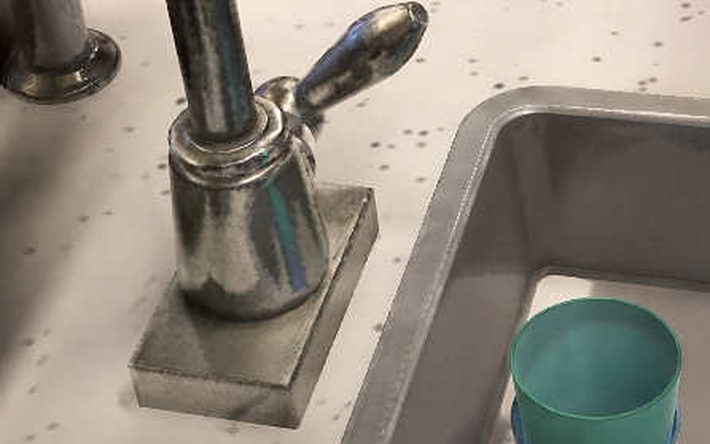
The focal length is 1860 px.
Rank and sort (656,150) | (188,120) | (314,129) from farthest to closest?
1. (656,150)
2. (314,129)
3. (188,120)

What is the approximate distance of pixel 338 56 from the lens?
55.9 cm

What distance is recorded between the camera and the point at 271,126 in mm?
530

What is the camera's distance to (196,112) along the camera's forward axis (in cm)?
52.1

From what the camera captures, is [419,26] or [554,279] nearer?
[419,26]

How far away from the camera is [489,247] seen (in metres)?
0.63

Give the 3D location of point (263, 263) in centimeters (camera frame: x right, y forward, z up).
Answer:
(-2.7, 54.0, -1.2)

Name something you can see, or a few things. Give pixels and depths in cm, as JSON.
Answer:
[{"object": "tap lever", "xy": [343, 77], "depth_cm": 56.0}, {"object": "teal cup", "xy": [583, 411], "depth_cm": 56.4}]

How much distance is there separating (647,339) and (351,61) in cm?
12.0

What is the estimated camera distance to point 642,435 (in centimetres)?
51.3

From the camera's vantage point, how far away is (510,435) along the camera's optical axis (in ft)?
2.04

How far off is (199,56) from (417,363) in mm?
119

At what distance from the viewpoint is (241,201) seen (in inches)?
20.74

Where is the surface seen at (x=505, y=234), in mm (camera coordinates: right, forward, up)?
(52, 646, -4)

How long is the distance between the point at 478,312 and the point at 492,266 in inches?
0.86

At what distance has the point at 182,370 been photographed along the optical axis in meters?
0.54

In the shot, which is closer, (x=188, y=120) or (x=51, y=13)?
(x=188, y=120)

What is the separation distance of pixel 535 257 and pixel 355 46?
153mm
